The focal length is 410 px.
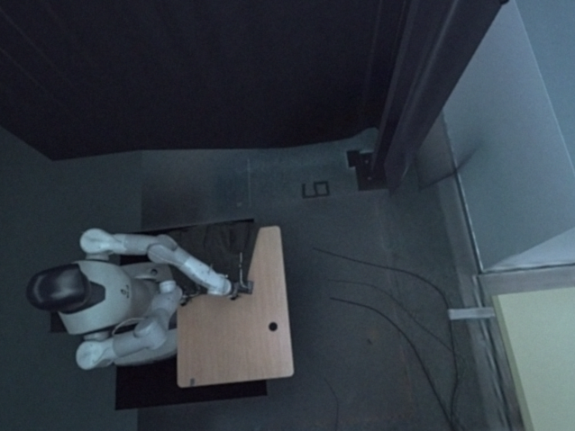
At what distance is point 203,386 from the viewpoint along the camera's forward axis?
8.747 feet

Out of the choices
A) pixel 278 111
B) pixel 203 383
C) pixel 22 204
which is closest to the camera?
pixel 203 383

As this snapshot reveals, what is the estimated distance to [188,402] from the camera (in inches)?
104.03

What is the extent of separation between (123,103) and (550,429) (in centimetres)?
286.5

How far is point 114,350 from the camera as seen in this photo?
167.4cm

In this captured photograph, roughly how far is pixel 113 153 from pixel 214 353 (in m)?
1.885

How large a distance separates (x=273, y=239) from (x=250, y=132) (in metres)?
0.941

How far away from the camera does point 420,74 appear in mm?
1843

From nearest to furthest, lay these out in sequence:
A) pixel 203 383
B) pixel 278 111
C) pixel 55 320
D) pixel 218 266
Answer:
pixel 55 320 → pixel 203 383 → pixel 218 266 → pixel 278 111

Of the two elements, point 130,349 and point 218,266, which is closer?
point 130,349

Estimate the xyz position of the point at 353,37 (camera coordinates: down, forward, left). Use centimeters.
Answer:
(-91.3, 210.4, -33.9)

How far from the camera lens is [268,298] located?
2206 mm

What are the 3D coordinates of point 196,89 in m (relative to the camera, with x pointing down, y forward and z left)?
(-0.751, 2.448, 0.545)

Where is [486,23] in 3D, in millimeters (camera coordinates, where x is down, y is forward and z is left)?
(-543, 1164, -563)

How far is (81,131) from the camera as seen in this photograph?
289.5 centimetres

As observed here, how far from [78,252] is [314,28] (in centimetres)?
229.5

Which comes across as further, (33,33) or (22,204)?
(22,204)

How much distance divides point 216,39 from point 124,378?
7.200 ft

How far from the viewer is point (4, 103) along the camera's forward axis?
2532 millimetres

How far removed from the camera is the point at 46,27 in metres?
2.007

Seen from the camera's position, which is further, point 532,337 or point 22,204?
point 22,204

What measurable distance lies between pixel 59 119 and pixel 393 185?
2229mm

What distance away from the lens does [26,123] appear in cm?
274.2
